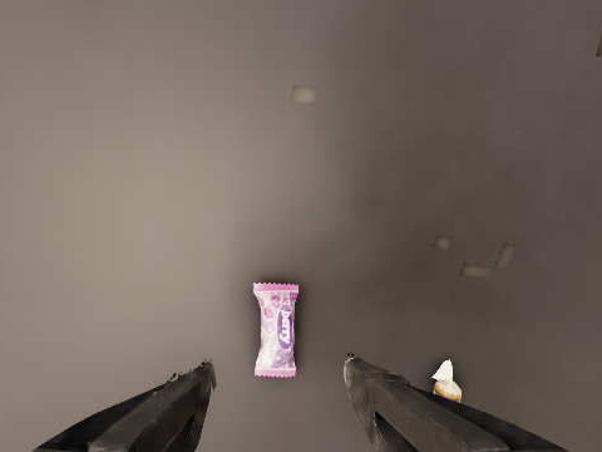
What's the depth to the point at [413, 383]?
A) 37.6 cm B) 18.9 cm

B)

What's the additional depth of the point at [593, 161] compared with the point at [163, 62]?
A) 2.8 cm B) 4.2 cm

B)

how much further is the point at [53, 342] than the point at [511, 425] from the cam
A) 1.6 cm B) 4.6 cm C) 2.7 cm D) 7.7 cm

D)

